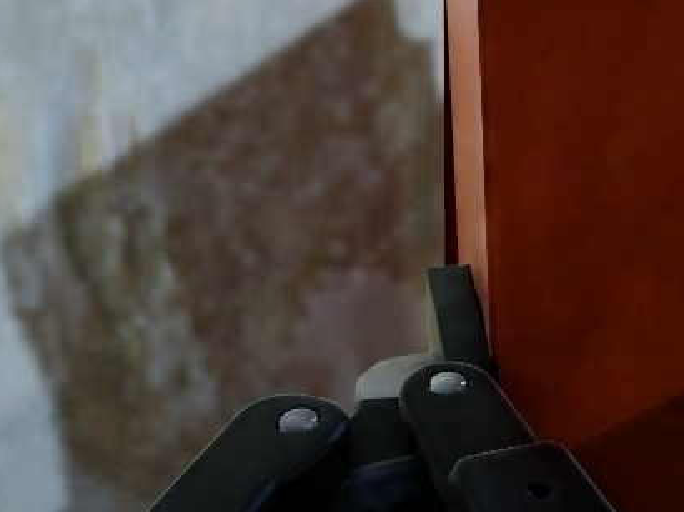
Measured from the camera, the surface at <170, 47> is 17.4cm away.
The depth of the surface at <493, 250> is 12.8cm.
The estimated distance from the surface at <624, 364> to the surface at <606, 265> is 1.4cm.
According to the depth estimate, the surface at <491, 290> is 13.0cm from the camera.
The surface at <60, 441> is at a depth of 16.0cm.
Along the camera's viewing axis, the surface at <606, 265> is 12.8cm out.
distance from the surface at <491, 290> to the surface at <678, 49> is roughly 3.7cm
